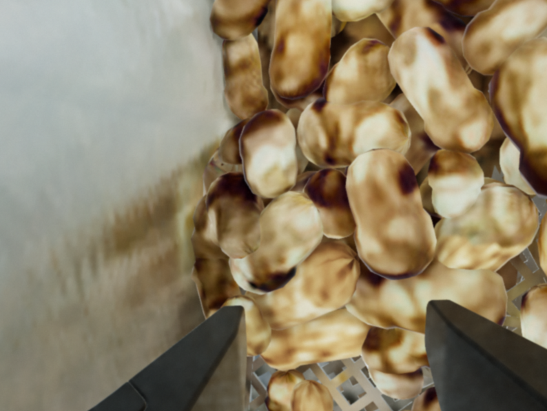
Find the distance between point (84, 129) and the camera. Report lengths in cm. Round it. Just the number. 17
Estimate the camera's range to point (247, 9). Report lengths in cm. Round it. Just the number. 20
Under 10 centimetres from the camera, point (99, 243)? no
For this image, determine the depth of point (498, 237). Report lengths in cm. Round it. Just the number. 18
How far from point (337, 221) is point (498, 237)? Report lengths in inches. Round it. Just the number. 2
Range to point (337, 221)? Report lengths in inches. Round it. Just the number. 8
